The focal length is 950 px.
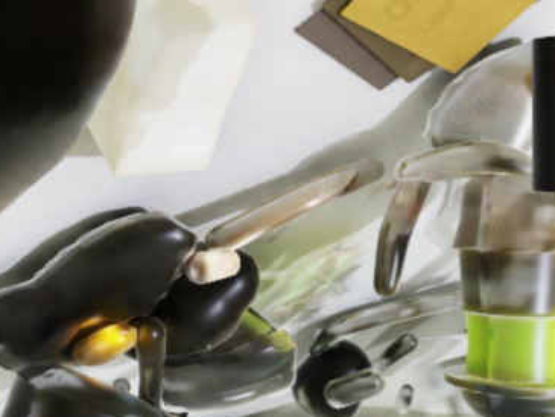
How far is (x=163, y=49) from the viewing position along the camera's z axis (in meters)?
0.253

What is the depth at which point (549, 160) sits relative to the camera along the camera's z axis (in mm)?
167

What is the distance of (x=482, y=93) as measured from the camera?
32.1 cm

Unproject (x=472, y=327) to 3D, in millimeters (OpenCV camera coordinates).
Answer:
(59, 37, 309)

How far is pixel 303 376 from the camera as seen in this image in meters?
0.454

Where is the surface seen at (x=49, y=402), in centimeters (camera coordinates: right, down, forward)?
(-7.7, 6.6, 31.4)

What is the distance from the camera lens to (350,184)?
1.134 ft

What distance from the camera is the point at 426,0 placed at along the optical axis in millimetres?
296

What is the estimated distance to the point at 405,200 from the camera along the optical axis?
0.324 meters

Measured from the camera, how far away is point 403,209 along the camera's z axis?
0.324m

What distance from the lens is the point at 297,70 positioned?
31.4 cm

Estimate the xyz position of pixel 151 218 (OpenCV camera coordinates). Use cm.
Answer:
(-4.6, 0.4, 33.9)
